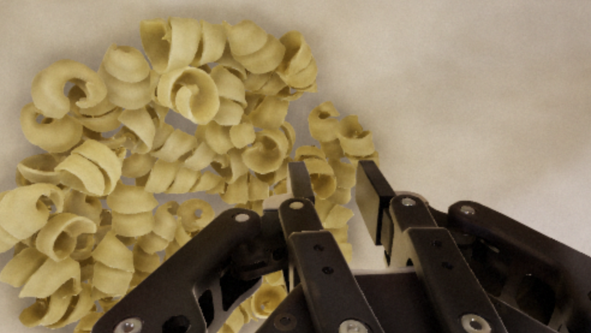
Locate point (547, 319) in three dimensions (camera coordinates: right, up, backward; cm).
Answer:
(7.3, -4.4, -10.9)

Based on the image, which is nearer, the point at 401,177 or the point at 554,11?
the point at 554,11

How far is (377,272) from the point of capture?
0.101 metres

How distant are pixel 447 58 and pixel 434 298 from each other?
96 mm

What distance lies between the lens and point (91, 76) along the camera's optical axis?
0.139 metres

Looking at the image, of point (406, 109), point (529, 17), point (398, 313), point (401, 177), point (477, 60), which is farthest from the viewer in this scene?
point (401, 177)

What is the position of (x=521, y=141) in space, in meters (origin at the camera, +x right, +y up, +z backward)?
(0.088, 0.010, -0.145)

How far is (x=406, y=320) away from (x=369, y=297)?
0.010m

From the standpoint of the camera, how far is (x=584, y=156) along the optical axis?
0.130 m

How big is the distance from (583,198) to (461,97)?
0.187 feet

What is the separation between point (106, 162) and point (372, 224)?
0.107 m

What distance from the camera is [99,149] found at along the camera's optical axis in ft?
0.491

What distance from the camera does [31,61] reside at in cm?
12.8

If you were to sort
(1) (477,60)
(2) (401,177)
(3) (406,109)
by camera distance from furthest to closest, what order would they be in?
1. (2) (401,177)
2. (3) (406,109)
3. (1) (477,60)

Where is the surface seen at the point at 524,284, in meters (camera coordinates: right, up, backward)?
(0.069, -0.035, -0.113)

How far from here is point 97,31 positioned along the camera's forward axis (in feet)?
0.451

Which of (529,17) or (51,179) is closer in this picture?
(529,17)

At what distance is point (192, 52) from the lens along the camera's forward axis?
14.4 cm

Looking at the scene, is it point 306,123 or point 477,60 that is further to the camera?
point 306,123

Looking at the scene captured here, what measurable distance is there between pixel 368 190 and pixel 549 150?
0.068 metres

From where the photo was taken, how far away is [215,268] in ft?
0.338

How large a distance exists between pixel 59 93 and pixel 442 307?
0.137 meters

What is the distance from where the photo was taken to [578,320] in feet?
0.287
